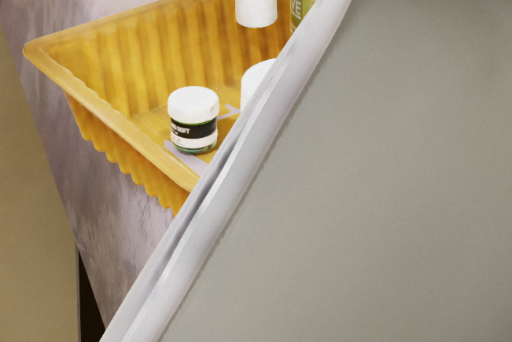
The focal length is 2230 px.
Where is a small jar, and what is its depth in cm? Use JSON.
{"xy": [206, 141], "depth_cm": 141.7}
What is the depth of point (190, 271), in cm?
110.1
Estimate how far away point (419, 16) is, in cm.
107.9
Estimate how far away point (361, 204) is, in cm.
110.4
